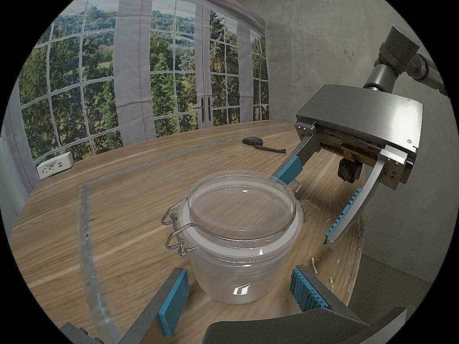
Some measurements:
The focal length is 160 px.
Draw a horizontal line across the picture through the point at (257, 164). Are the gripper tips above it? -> No.
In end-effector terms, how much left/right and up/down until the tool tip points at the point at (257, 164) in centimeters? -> 5.7 centimeters to the right and 11.7 centimeters up.
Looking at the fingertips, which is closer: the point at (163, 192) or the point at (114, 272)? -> The point at (114, 272).
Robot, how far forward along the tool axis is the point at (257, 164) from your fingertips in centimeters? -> Roughly 26.6 centimeters.
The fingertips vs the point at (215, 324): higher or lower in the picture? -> Higher.
